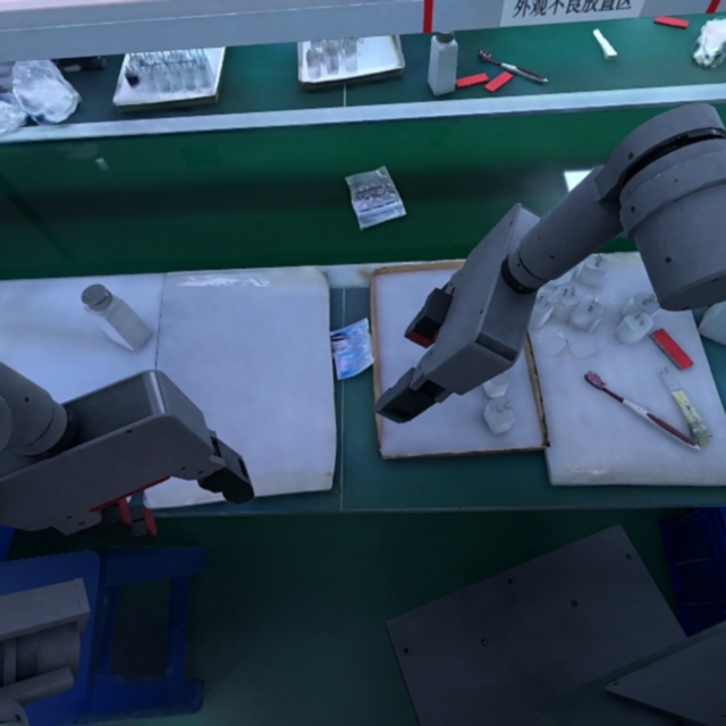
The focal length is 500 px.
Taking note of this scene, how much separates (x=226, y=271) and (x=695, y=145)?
808mm

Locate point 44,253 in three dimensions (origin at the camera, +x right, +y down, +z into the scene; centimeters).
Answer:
(-65.1, -22.4, 102.7)

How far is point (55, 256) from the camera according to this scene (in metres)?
1.02

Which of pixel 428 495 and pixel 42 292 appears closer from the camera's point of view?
pixel 428 495

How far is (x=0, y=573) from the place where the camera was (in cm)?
100.1

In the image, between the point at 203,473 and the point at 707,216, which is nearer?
the point at 707,216

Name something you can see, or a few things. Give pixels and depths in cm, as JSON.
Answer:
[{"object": "red block", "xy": [676, 353], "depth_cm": 80.3}, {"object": "plastic package", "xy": [369, 194], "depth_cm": 102.2}]

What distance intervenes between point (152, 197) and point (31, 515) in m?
0.83

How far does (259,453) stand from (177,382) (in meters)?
0.20

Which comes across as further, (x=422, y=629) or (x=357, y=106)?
(x=357, y=106)

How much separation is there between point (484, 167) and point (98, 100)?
952mm

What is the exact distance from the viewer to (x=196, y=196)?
107.3 cm

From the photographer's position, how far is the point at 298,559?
1413 mm

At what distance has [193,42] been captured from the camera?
0.58 m

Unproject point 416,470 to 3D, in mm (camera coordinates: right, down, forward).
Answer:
(82, 163, 763)

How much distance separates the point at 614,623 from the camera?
3.085ft

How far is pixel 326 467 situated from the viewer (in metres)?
0.76

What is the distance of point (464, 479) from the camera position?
0.75 m
